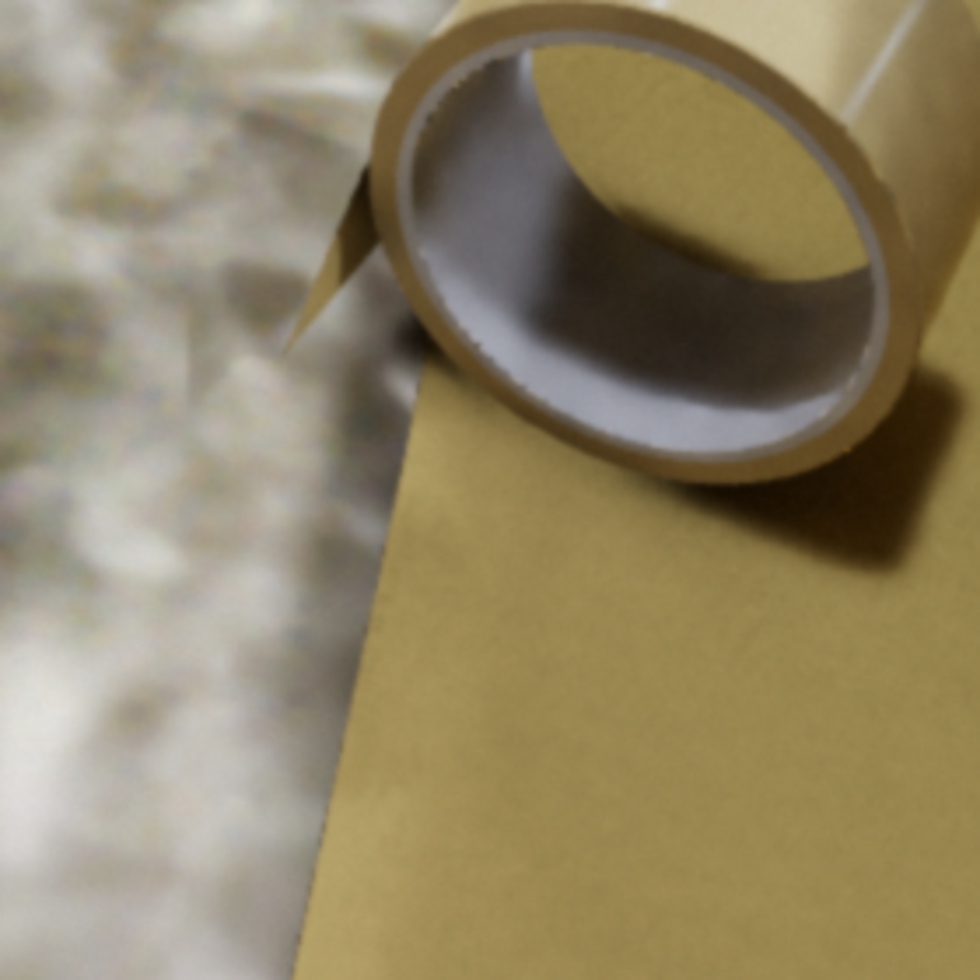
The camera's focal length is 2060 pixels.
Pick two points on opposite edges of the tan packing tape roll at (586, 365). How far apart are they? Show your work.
Real span ≈ 8.8 cm
Opposite edges: (409, 57), (958, 272)
Span in the image = √((958 - 409)² + (272 - 57)²) = 590 px
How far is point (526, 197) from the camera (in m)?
0.361
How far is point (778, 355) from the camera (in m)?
0.352
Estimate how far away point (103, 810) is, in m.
0.289
